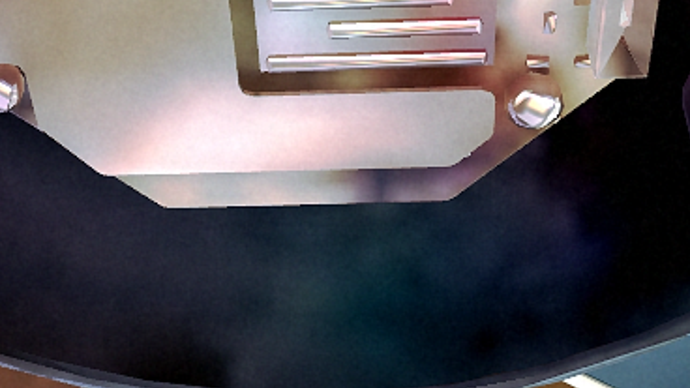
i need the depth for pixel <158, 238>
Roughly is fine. 4 inches
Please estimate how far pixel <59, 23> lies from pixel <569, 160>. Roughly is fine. 2 inches
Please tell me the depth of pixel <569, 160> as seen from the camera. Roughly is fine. 4 inches
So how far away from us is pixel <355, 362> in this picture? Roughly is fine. 4 inches
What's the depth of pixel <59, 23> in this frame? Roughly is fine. 4 inches
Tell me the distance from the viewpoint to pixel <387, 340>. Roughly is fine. 4 inches
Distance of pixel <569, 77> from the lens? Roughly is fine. 4 inches
